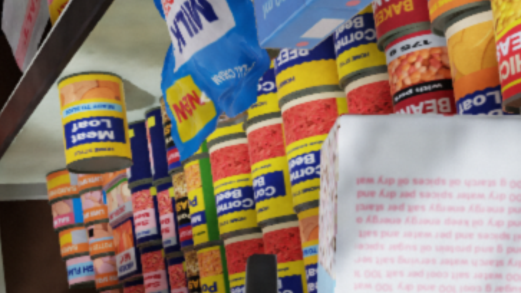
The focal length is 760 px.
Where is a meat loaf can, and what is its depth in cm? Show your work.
Position in the image: (86, 137)
Endpoints: (89, 71), (100, 173)
Size in the image = sqrt((100 - 89)**2 + (173 - 71)**2) = 103 px
Physical size ~ 10.7 cm
Distance from the camera = focal length * physical size / size in the image = 760 * 10.7 / 103 = 79.0 cm
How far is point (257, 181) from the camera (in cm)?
66.0
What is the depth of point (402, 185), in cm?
14.4
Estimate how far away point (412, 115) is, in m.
0.144
